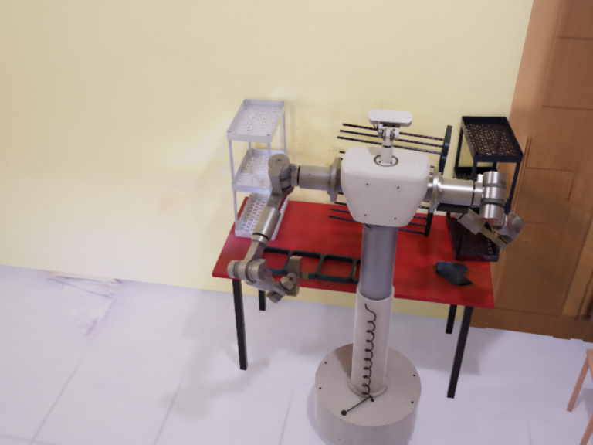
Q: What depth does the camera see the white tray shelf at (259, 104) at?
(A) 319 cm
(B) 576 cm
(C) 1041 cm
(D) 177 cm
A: A
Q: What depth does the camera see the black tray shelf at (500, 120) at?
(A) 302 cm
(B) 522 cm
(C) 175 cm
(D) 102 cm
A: A
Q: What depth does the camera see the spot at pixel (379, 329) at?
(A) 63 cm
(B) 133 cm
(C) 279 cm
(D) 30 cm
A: C
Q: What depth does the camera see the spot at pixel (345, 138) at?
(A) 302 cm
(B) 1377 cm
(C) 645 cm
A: A
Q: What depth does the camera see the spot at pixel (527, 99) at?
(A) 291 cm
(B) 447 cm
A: A
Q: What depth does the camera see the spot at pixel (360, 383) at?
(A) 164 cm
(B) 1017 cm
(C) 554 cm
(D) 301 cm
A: D
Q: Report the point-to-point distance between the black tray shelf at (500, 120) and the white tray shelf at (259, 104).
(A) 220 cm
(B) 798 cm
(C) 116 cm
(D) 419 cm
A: C
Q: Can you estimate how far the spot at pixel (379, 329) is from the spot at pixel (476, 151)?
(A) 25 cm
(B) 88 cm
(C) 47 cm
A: B
